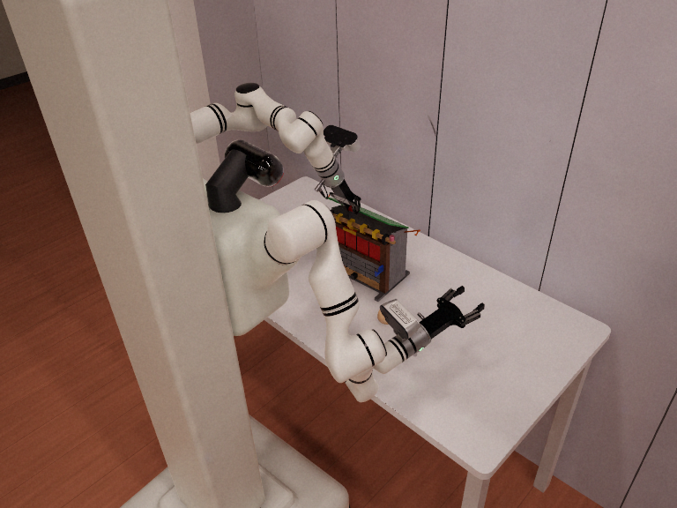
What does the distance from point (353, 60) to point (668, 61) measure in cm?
89.1

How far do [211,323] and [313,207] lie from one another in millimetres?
328

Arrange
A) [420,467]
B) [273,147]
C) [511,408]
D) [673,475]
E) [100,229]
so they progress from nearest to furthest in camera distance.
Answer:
[100,229], [511,408], [673,475], [420,467], [273,147]

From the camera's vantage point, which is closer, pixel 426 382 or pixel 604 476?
pixel 426 382

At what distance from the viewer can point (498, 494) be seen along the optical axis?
2004mm

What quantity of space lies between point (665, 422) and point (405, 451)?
2.861 feet

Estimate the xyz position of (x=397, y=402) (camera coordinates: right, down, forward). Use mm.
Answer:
(138, 351, 1406)

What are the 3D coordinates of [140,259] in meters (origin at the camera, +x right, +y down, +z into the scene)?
(-0.329, 0.010, 0.988)

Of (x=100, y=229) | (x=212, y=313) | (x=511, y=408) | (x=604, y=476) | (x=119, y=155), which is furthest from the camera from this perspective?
(x=604, y=476)

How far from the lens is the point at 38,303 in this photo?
9.300ft

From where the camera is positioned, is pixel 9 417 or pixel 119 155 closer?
pixel 119 155

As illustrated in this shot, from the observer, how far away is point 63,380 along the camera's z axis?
8.050 ft

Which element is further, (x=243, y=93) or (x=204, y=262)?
(x=243, y=93)

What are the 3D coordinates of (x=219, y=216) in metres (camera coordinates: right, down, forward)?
(-0.237, -0.075, 1.191)

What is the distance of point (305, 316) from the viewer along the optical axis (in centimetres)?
164.7

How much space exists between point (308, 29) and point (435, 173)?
0.613 m

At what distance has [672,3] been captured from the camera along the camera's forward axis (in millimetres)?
1143

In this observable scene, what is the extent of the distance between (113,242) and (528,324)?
1.084m

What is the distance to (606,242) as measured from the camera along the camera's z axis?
148.5 centimetres

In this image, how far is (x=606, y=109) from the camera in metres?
1.325

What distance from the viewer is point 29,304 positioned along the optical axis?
2.831 metres

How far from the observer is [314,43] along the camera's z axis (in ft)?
6.210

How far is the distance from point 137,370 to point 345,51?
1.111 m
